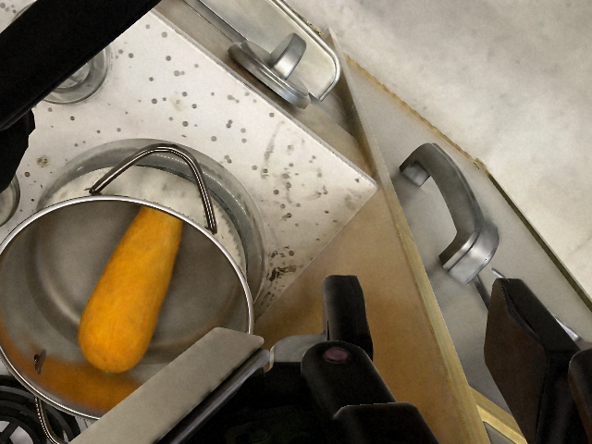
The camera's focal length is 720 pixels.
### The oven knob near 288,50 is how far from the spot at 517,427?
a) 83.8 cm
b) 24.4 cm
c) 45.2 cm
b

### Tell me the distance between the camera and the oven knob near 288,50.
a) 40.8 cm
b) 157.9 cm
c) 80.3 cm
a

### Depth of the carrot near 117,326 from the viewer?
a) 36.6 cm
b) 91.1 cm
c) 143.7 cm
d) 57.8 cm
a

